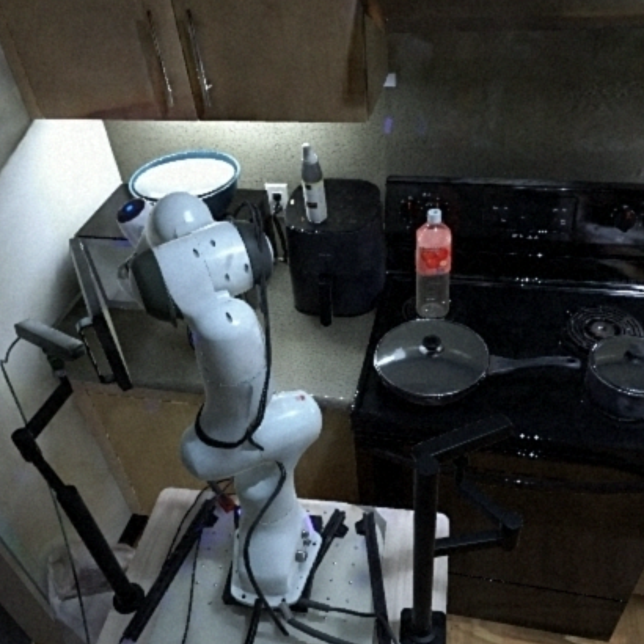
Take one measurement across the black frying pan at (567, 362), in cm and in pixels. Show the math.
True span ≈ 19.1 cm
Edges: (490, 365), (578, 358)
Apparent span = √((578 − 490)² + (365 − 358)²) = 88 px
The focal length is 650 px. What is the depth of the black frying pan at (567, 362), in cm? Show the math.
Distance from the camera = focal length × true span ÷ apparent span = 650 × 19.1 ÷ 88 = 141.1 cm
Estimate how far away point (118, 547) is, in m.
2.159
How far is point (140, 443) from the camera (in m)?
2.017
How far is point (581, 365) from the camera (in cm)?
158.3
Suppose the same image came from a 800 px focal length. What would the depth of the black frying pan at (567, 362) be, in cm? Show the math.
Distance from the camera = focal length × true span ÷ apparent span = 800 × 19.1 ÷ 88 = 173.6 cm
